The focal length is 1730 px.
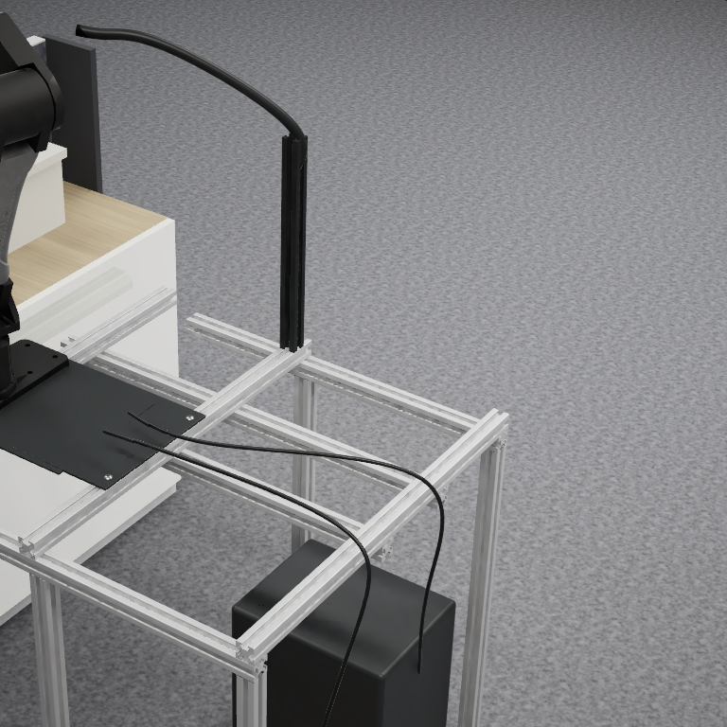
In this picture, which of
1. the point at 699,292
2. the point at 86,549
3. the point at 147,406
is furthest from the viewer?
the point at 699,292

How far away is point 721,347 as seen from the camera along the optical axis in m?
3.152

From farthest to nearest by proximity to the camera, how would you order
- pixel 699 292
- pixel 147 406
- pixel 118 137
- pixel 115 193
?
pixel 118 137 → pixel 115 193 → pixel 699 292 → pixel 147 406

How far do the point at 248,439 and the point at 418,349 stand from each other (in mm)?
418

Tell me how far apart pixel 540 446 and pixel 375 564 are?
42.7 centimetres

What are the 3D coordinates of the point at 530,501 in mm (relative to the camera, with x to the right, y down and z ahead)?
(264, 217, 2729)

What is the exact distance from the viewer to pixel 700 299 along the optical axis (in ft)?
10.833

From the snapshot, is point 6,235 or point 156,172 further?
point 156,172

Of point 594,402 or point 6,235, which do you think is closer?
point 6,235

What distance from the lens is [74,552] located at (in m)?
2.509

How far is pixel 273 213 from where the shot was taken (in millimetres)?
3546

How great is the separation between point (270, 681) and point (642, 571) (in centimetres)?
81.6

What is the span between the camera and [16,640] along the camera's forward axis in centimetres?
240.9

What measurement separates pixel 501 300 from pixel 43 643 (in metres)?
1.722

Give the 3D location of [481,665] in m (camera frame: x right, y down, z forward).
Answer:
(0.138, 0.354, 2.026)

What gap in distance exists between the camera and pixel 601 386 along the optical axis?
3.025 meters

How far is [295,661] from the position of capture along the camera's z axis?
1.924m

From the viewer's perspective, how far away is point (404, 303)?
10.662 feet

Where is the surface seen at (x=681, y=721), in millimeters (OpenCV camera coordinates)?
(426, 480, 2317)

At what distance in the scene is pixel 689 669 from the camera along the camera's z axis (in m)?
2.406

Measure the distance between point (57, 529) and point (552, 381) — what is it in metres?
1.524

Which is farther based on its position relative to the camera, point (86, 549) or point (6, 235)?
point (86, 549)

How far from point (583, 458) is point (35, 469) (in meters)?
0.936
